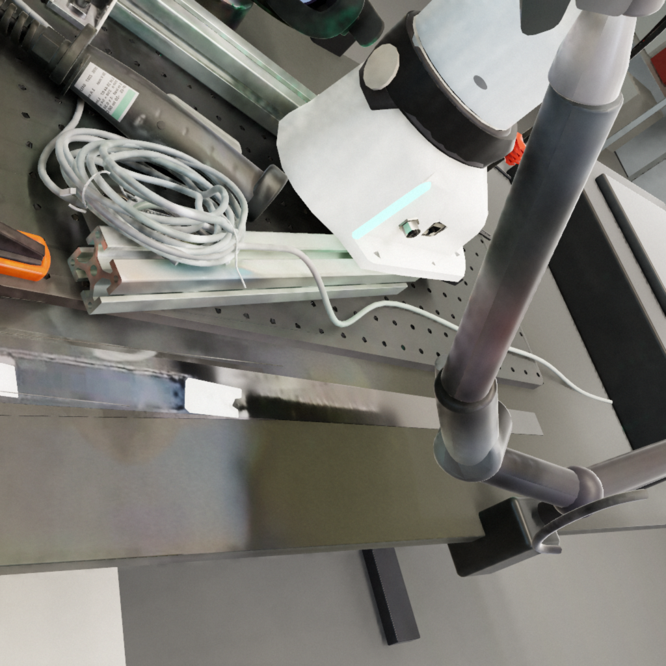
<question>Next: depth of the spot at pixel (481, 490) minus depth of the coiled gray cable near (203, 254).
A. 30.4 centimetres
B. 44.4 centimetres
C. 20.8 centimetres</question>
<answer>C.</answer>
<question>Can you tell how far the spot at pixel (498, 79) is from the camera?
A. 95.7 centimetres
B. 54.9 centimetres</question>
<answer>B.</answer>
<question>The spot at pixel (302, 417) — depth?
A. 81.0 centimetres
B. 57.4 centimetres
C. 40.6 centimetres</question>
<answer>B.</answer>
<question>Could you figure out which of the spot at pixel (128, 63) and the spot at pixel (120, 250) is farther away?
A. the spot at pixel (128, 63)
B. the spot at pixel (120, 250)</question>
<answer>A.</answer>
<question>What is the true 3D distance from the coiled gray cable near (203, 254) to the spot at pixel (481, 490)?
A. 34.6 centimetres
B. 16.4 centimetres</question>
<answer>A.</answer>
<question>What distance separates the spot at pixel (120, 250) from the spot at pixel (356, 296)?
A. 25.1 centimetres
B. 13.1 centimetres</question>
<answer>A.</answer>
<question>Can you estimate how far the spot at pixel (336, 274) is from the spot at pixel (302, 417)?
A. 83.4 centimetres
B. 22.0 centimetres
C. 11.3 centimetres
D. 42.8 centimetres</question>
<answer>C.</answer>
<question>Is distance camera to the spot at pixel (336, 274) smaller than 100 centimetres?
A. No
B. Yes</question>
<answer>B.</answer>
